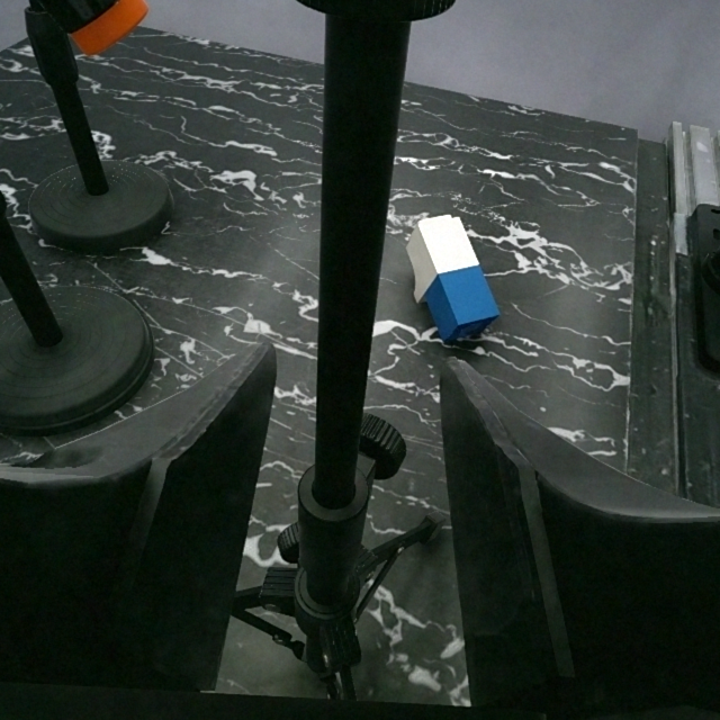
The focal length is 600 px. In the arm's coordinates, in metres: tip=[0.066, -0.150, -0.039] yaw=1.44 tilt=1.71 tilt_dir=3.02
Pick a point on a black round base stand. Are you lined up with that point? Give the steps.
Black round base stand: at (128, 203)
Going straight down, the gripper lands at: (350, 423)
Gap right in the image ≈ -0.184 m
Gap up in the image ≈ 0.299 m
Image right, in the arm's axes = (cos(yaw), sin(yaw)) = (cos(1.44), sin(1.44)) = (0.130, 0.991)
Image up, in the arm's axes = (-sin(yaw), cos(yaw)) = (-0.991, 0.130)
Move = gap right × image right + gap up × image up = -0.184 × (0.130, 0.991) + 0.299 × (-0.991, 0.130) = (-0.320, -0.143) m
Target = tip + move = (0.066, -0.150) + (-0.320, -0.143) = (-0.254, -0.293) m
Length of the move = √((-0.320)² + (-0.143)²) = 0.350 m
Lined up (within 0.02 m)? 0.350 ≥ 0.02, so no
